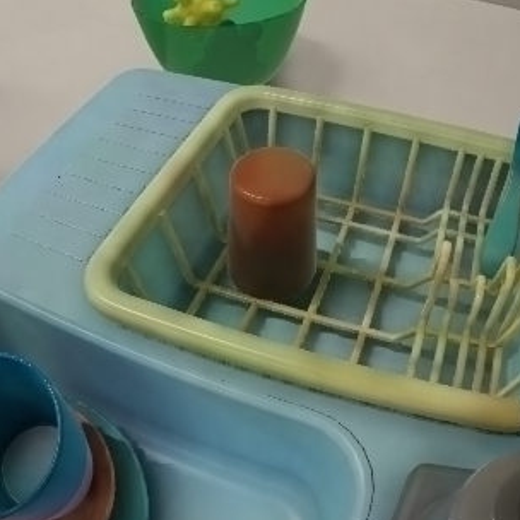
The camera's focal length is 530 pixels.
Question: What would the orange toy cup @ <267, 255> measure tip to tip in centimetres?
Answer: Roughly 7 cm at its longest.

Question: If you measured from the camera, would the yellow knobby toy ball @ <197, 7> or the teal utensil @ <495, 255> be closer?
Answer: It looks like the teal utensil is nearer.

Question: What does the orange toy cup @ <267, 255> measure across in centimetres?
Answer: About 4 cm.

